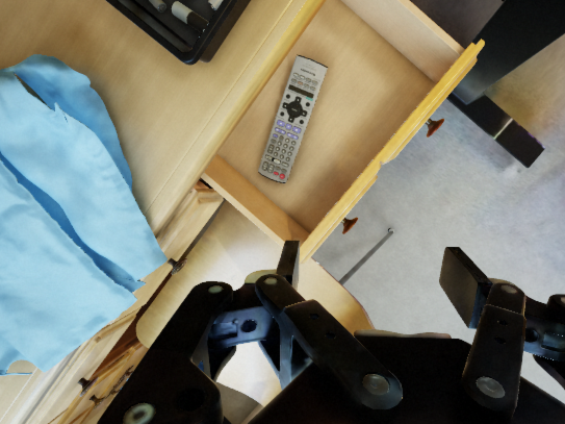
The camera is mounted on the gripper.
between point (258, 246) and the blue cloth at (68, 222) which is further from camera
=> Point (258, 246).
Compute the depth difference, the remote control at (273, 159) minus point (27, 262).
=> ~0.117 m.
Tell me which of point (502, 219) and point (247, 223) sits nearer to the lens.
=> Point (247, 223).
